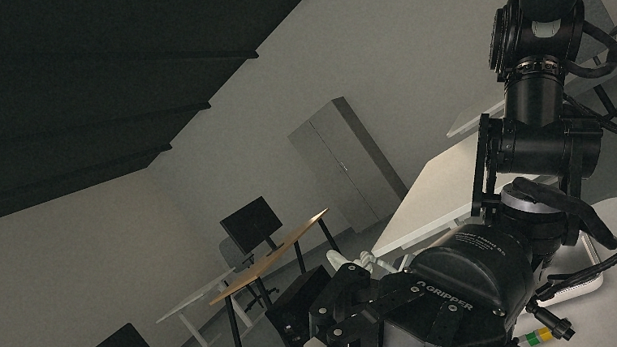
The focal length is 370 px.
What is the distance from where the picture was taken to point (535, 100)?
350 millimetres

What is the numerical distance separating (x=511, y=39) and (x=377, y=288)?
318 millimetres

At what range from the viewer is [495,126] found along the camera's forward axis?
0.353 metres

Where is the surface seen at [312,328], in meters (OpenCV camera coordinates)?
(0.003, 0.091, 0.212)

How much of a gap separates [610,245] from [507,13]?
0.875ft

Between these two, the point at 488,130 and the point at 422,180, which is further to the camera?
the point at 422,180

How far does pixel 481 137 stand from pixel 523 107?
5.7 centimetres

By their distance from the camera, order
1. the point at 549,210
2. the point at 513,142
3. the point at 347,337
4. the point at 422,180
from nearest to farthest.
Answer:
the point at 347,337 → the point at 549,210 → the point at 513,142 → the point at 422,180

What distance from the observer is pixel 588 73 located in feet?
1.176

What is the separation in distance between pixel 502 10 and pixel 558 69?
0.097 meters

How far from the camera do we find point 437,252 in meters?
0.231

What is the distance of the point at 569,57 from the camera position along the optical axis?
0.379m

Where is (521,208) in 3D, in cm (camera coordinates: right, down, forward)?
(18.3, 3.0, 30.0)

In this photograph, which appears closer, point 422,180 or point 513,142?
point 513,142

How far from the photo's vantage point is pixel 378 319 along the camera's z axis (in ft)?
0.657

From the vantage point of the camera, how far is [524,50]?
0.394m

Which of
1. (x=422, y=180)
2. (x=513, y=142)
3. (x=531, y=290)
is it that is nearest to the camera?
(x=531, y=290)

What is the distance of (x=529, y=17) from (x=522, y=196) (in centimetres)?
20.8

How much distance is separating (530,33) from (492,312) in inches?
12.72

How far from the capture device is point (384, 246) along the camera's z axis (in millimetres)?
1213

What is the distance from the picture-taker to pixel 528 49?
39.2 cm

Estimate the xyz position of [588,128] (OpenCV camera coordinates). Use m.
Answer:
(0.255, -0.041, 0.315)

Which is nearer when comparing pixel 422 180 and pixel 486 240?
pixel 486 240
